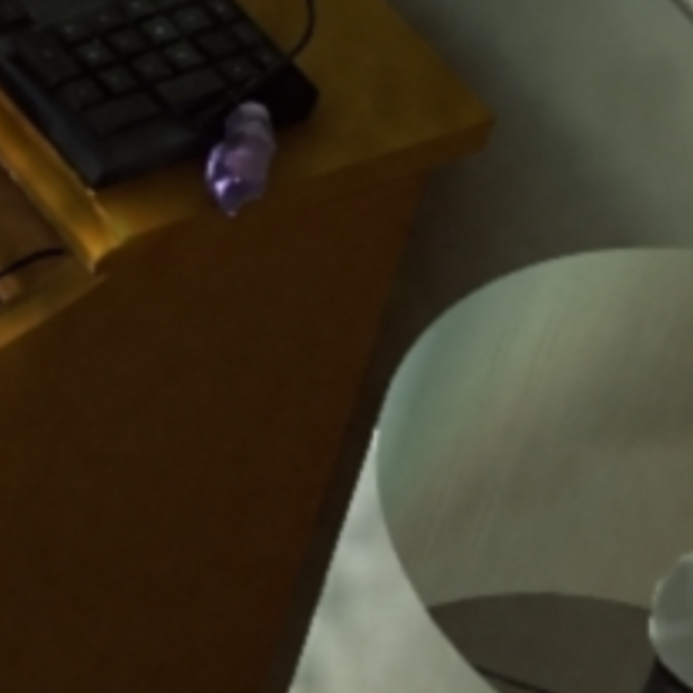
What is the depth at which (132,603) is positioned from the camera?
2014 millimetres

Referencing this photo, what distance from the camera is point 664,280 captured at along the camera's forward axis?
169.9 cm

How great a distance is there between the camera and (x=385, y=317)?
2.108m

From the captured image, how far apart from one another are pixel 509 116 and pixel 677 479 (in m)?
0.263

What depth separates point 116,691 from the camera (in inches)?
81.36

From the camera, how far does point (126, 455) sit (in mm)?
1912

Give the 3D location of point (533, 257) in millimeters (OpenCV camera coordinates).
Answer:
(94, -45, 1987)

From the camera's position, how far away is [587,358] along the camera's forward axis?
5.656 ft

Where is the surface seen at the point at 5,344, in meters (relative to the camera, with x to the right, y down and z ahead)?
(-0.155, -0.001, 1.787)

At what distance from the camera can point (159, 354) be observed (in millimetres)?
1868

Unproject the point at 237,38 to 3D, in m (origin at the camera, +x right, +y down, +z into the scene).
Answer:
(-0.051, -0.145, 1.860)

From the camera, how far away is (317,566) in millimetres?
2230

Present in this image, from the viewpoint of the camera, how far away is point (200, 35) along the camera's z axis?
186.0 cm
